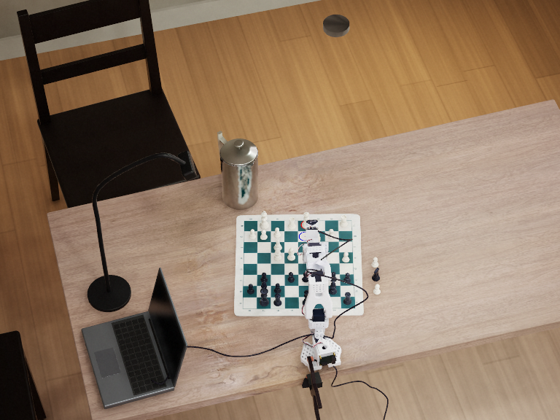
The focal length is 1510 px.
The laptop at <128, 377> is how far from the metal container at <234, 191>? Answer in meters.
=> 0.64m
For this photo, is the chair at <92, 156> or the laptop at <128, 377> closer to the camera?
=> the laptop
For this image, determine the depth of the metal container at <234, 191>. Answer in meters.
=> 4.27m
how far away is the point at <289, 13> from the camera in this shot
Answer in meters.
=> 5.92m
What's the z-distance of the point at <181, 46> from the camera? Answer in meters.
=> 5.80m
Camera distance of the point at <443, 29>? Answer in meters.
=> 5.86m
